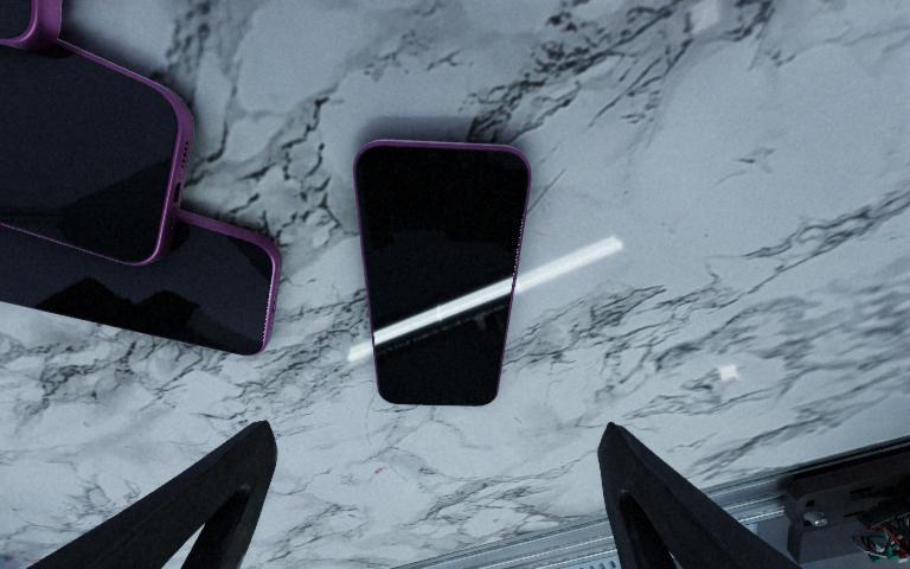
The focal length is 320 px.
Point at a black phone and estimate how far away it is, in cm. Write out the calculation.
Location: (456, 269)
Endpoints: (363, 271), (517, 275)
Span in the image = √((517 - 363)² + (275 - 271)²) = 154 px
True span ≈ 7.1 cm
Distance from the camera = focal length · true span / span in the image = 320 · 7.1 / 154 = 14.8 cm
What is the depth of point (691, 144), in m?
0.134
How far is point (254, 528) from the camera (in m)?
0.082
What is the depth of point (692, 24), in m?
0.115
